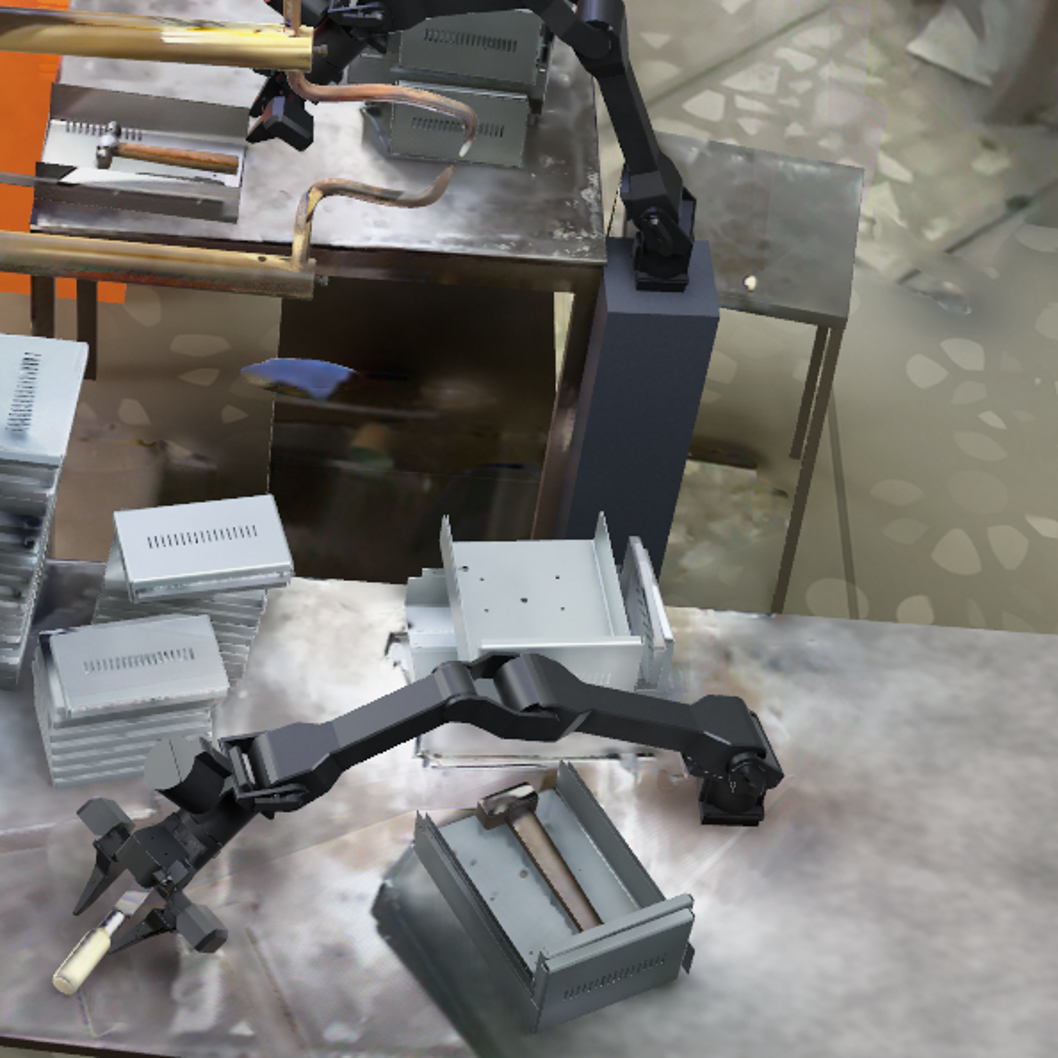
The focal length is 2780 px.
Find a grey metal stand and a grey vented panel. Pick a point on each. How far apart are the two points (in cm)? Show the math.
Grey metal stand: at (772, 234), depth: about 388.4 cm
Grey vented panel: at (134, 538), depth: about 291.5 cm
Gap across the image: about 94.6 cm
Depth gap = 388.4 - 291.5 = 96.9 cm
Straight-line distance = sqrt(gap across the image^2 + depth gap^2) = sqrt(94.6^2 + 96.9^2) = 135.4 cm
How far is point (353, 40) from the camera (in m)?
3.251
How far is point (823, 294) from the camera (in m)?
3.808
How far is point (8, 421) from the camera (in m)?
2.758
